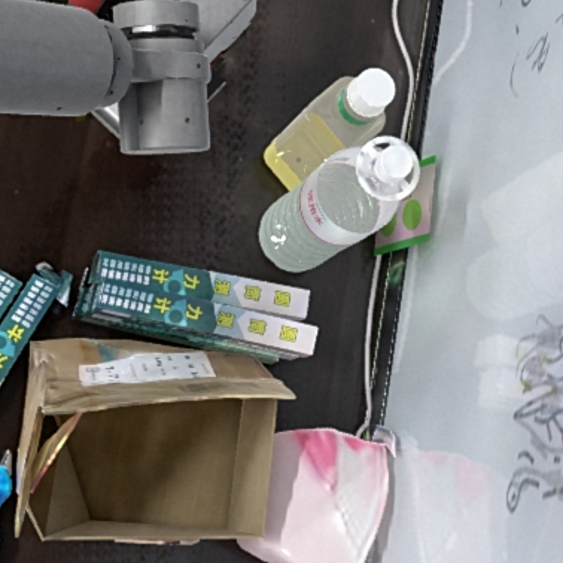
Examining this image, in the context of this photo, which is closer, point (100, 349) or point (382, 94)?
point (382, 94)

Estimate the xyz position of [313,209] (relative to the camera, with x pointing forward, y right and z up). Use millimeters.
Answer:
(1122, 31, 69)

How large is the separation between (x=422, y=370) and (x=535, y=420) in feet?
0.883

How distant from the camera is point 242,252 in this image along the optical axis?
1.301 meters

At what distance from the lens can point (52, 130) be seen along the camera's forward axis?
1.267 m

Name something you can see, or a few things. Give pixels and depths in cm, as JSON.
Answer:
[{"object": "water bottle", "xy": [356, 204], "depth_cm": 106.8}, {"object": "cardboard box", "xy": [127, 475], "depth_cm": 121.7}, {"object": "pink plastic packaging", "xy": [320, 469], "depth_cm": 117.5}]

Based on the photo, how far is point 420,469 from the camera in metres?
1.142

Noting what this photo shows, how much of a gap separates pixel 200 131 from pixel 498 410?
1.185ft

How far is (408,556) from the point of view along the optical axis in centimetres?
112.2

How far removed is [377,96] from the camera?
3.636 ft

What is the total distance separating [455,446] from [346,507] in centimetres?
14.6

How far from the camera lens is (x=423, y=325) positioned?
122.2 cm

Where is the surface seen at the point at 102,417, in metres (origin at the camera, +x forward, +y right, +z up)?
(1.221, -0.185, -0.141)

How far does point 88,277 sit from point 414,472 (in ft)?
1.305

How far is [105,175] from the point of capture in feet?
4.180

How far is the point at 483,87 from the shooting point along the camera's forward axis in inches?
47.68
